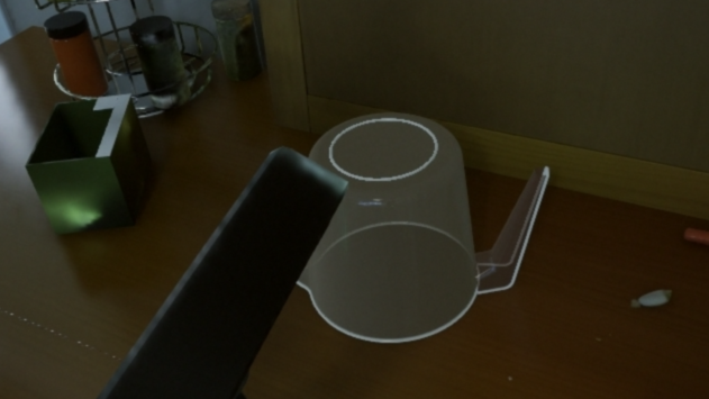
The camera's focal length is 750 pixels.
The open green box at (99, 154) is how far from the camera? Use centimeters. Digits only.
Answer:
61.8
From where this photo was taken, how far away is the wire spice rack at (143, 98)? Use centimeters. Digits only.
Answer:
83.1
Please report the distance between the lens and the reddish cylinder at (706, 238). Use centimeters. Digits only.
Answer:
57.4
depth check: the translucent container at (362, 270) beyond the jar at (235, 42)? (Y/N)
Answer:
N
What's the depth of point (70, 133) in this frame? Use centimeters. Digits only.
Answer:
71.5
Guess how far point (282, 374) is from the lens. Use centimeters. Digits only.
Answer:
51.9
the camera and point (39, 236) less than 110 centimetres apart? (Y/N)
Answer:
Y
